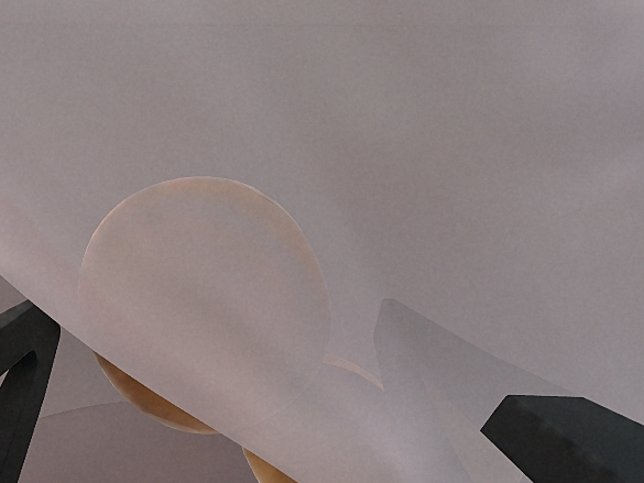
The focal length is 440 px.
Prompt: Which object, the spot at pixel (560, 408) or the spot at pixel (106, 370), has more distance to the camera? Reply in plain English.
Response: My answer is the spot at pixel (106, 370).

Prompt: Between the spot at pixel (33, 321) and the spot at pixel (127, 382), what's the distance? Reply in plain English.
Response: Close to 0.028 m.

Prompt: How much is the distance from the spot at pixel (106, 370) to the spot at pixel (592, 420)? Reply in plain English.
Response: It comes to 0.101 m.

